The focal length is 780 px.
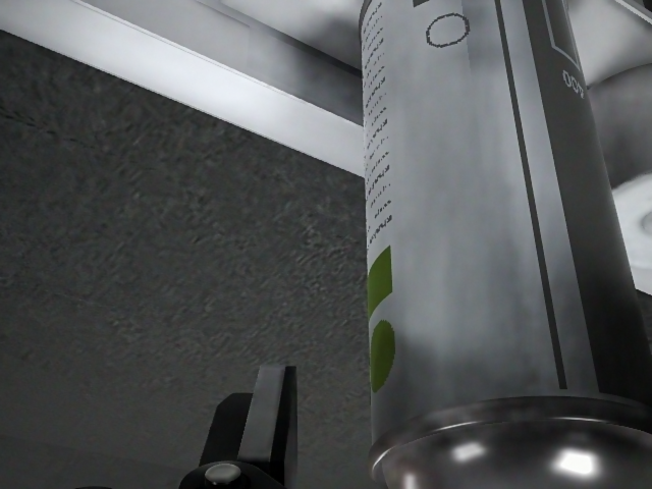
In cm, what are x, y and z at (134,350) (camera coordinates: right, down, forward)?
(-48.7, 27.1, 198.6)

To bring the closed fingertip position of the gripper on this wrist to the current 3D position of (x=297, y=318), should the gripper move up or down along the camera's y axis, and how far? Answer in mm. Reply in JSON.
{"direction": "down", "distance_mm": 144}

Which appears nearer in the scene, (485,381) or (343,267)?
(485,381)

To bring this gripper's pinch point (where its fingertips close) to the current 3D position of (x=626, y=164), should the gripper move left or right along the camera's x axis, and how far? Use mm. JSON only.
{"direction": "right", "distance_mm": 59}

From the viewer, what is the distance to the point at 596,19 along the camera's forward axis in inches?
9.84

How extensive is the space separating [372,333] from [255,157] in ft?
3.850

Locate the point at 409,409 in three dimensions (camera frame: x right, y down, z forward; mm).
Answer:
(17, 34, 160)

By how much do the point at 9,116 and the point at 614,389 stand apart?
1.267 metres

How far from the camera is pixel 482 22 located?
0.205m

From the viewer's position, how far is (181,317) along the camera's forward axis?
183.1 cm

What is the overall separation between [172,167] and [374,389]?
4.042 ft

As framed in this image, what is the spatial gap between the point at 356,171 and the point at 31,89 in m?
1.061

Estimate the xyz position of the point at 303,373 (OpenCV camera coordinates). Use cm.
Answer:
(-6.1, 34.6, 209.1)

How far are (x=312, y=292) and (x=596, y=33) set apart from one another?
58.58 inches

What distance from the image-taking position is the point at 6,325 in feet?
6.156

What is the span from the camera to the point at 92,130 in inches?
50.65

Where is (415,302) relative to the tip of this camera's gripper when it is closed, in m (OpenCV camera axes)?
(-0.018, -0.016, 0.003)

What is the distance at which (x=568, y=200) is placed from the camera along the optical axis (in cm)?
17.6

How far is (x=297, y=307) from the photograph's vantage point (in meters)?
1.783

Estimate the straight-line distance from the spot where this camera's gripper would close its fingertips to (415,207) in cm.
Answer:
4.4

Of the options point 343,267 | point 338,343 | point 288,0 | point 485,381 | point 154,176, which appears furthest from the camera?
point 338,343

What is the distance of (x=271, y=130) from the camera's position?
10.29 inches

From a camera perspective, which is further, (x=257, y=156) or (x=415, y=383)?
(x=257, y=156)

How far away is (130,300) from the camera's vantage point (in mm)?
1764

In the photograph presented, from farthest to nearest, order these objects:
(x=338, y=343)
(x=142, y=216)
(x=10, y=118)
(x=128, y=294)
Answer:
(x=338, y=343), (x=128, y=294), (x=142, y=216), (x=10, y=118)

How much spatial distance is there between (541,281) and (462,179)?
0.032 meters

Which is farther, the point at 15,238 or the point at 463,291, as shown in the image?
the point at 15,238
